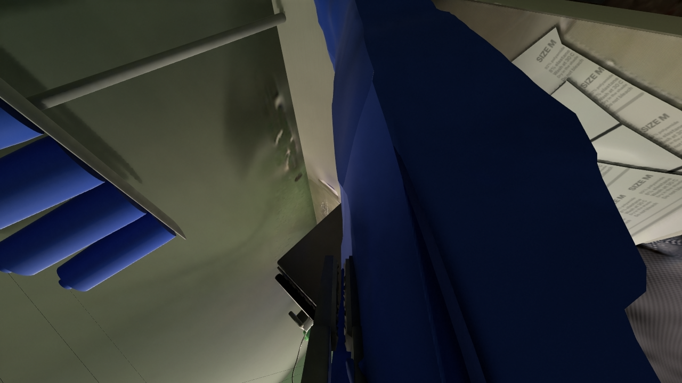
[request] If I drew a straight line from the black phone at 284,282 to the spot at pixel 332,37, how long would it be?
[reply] Approx. 289 mm
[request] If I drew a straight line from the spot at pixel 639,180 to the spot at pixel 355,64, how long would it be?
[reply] Approx. 263 mm
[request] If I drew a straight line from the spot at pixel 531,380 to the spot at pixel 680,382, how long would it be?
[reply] Approx. 921 mm
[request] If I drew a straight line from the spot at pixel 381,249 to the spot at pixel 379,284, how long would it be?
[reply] Approx. 11 mm
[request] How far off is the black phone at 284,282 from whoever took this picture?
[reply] Approx. 294 mm
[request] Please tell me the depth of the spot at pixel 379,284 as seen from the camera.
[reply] Approx. 72 mm
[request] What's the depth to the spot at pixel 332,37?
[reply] Approx. 239 mm
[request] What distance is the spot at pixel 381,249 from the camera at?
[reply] Approx. 73 mm
